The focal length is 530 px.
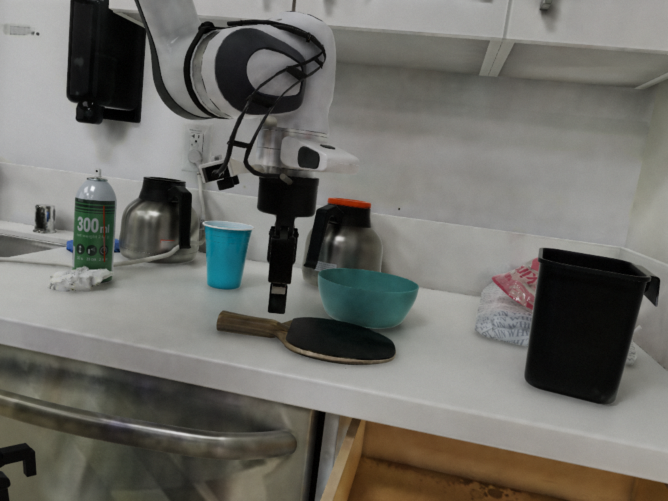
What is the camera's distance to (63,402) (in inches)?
28.07

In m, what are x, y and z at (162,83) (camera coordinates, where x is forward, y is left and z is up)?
(0.625, 0.201, 0.195)

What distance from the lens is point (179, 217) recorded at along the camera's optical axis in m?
1.08

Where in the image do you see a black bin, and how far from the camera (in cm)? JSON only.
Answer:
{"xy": [569, 353], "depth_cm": 65.2}

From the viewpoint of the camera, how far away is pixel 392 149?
3.926ft

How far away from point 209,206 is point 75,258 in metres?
0.42

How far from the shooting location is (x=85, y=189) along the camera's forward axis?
889 millimetres

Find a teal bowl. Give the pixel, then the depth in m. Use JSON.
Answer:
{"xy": [379, 305], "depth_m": 0.819}

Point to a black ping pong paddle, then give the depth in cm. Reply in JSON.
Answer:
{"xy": [376, 349], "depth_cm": 73.4}

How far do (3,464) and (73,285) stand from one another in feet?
1.65

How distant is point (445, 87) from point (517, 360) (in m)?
0.64

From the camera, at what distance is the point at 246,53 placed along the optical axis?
21.27 inches

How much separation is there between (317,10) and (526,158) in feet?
1.80

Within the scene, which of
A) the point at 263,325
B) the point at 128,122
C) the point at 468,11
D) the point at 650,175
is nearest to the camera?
the point at 263,325

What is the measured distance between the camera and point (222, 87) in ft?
1.79

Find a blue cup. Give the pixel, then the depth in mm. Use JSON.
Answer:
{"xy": [226, 276], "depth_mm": 972}

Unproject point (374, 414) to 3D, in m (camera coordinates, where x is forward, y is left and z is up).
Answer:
(0.618, -0.046, -0.190)

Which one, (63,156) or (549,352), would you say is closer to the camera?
(549,352)

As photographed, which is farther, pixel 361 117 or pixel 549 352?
pixel 361 117

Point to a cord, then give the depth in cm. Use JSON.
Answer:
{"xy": [15, 259], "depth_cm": 98.9}

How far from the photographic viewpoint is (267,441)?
0.63 meters

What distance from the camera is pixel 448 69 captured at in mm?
1123
